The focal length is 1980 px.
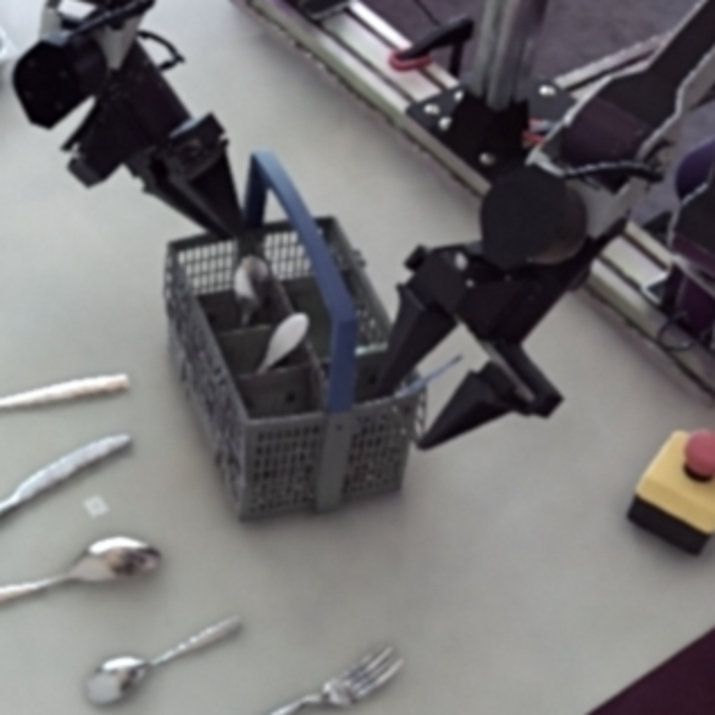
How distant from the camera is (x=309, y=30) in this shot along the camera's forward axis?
6.547 feet

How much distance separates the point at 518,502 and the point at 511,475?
0.096ft

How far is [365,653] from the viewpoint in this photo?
1501 mm

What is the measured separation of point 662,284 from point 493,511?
0.29 m

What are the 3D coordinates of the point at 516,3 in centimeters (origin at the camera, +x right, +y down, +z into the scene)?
(14.1, -31.4, 175.1)

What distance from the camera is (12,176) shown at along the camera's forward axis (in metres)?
1.85

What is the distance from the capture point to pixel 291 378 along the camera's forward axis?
1.56 meters

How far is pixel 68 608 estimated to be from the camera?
150.1 centimetres

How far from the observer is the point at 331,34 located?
6.592 feet

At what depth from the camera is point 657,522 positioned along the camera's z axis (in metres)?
1.60

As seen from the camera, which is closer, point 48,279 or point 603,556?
point 603,556

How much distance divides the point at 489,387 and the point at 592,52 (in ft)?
6.89

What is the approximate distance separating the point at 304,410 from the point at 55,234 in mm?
354

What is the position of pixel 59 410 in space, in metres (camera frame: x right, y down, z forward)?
(-0.248, 0.044, 1.643)

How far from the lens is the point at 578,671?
1.51m

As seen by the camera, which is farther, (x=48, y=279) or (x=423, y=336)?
(x=48, y=279)

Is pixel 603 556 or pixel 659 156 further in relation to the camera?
pixel 603 556
